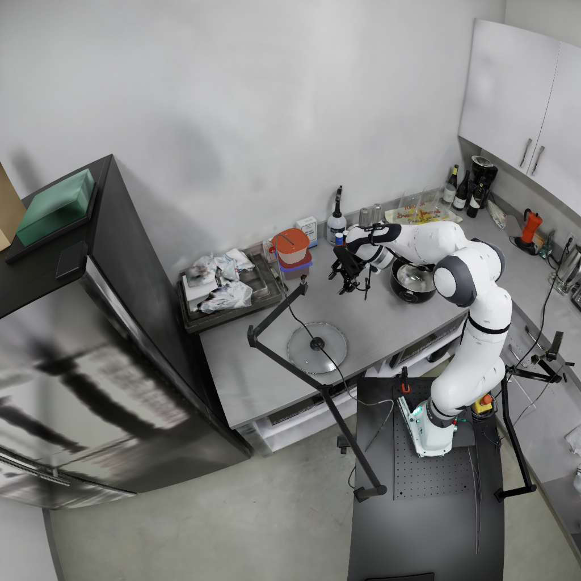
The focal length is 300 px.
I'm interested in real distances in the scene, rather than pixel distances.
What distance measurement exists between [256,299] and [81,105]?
3.484ft

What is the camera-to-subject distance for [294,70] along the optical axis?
3.189 ft

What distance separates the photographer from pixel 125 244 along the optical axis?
79.6cm

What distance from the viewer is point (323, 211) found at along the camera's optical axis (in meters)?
1.570

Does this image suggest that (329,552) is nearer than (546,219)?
Yes

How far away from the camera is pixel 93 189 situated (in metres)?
0.673

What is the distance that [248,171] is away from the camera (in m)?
1.229

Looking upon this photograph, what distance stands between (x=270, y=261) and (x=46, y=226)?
112.2cm

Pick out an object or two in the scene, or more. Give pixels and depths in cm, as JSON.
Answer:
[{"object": "green carton", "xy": [74, 189], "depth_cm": 58.2}, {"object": "black tray", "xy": [21, 250], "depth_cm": 53.6}, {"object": "fridge door", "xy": [149, 428], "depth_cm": 90.8}, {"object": "cupboard door", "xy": [523, 78], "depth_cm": 92.0}]

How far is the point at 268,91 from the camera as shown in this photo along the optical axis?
3.281ft

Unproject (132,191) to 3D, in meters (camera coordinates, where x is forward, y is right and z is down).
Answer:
(1.056, -0.635, -0.398)

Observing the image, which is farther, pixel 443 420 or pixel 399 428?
pixel 399 428

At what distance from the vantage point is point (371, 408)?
1073 mm

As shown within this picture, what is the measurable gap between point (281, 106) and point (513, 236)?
1.657 meters

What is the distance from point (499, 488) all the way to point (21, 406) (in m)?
1.624

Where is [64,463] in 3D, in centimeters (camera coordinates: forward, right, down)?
(87.6, -95.4, 73.1)

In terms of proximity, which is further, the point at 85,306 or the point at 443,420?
the point at 443,420

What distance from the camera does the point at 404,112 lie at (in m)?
1.291
